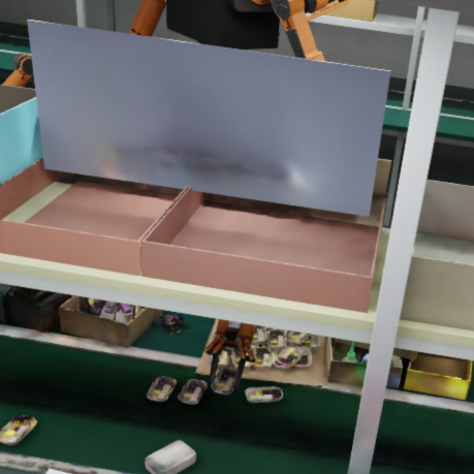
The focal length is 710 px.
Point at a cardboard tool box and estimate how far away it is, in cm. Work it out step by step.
Location: (115, 328)
Opposite edges: (59, 315), (147, 329)
Size in the image = √((147 − 59)² + (329 − 315)²) = 89 px
Real size ≈ 21.8 cm
Depth = focal length × real size / size in the image = 710 × 21.8 / 89 = 173.9 cm
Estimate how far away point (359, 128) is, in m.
1.297
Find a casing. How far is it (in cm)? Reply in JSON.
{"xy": [226, 387], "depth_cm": 162.1}
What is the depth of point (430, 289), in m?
1.144
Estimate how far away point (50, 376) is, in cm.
166.4
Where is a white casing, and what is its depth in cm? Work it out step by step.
Location: (170, 455)
Opposite edges: (149, 471), (192, 448)
Size in the image = √((192 − 149)² + (471 − 448)²) = 49 px
Real size ≈ 9.6 cm
Depth = focal length × real size / size in the image = 710 × 9.6 / 49 = 139.1 cm
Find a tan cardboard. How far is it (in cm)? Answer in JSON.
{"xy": [303, 376], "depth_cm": 176.0}
